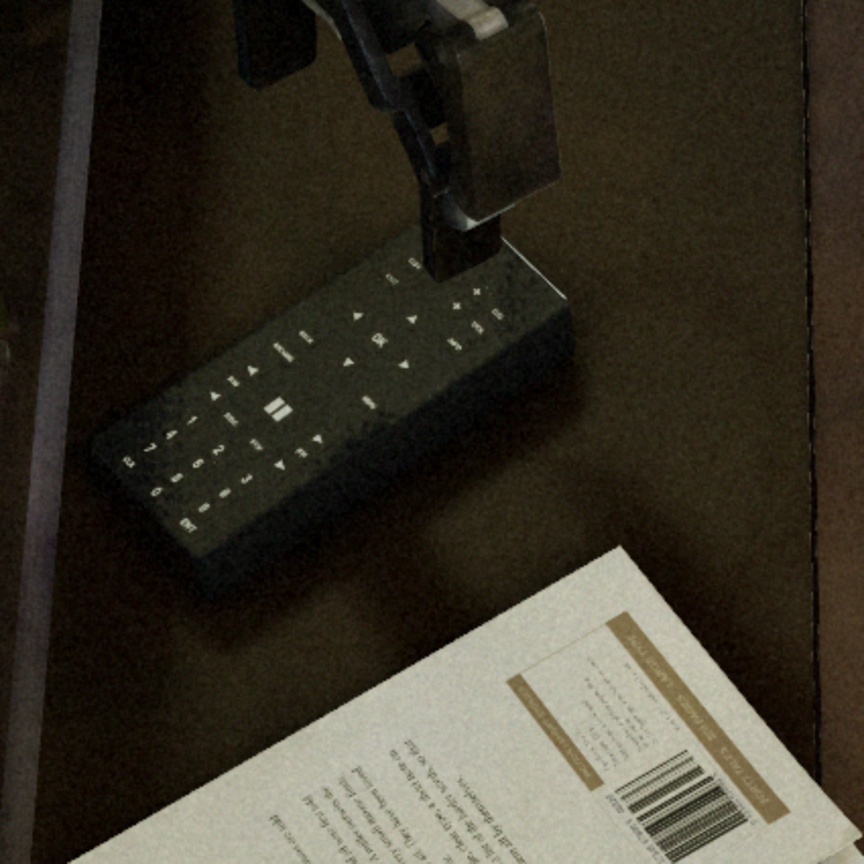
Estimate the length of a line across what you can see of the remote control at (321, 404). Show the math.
Real size ≈ 14.0 cm
Endpoints: (140, 528), (530, 262)
Size in pixels = √((530 − 140)² + (528 − 262)²) = 472 px
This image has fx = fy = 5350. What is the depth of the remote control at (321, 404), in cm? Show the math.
Distance = focal length × real size / size in pixels = 5350 × 14.0 / 472 = 158.7 cm
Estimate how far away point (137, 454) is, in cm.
154.9
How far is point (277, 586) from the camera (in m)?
1.545
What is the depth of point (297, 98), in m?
1.651
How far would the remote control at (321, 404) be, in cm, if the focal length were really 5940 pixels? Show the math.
Distance = focal length × real size / size in pixels = 5940 × 14.0 / 472 = 176.2 cm
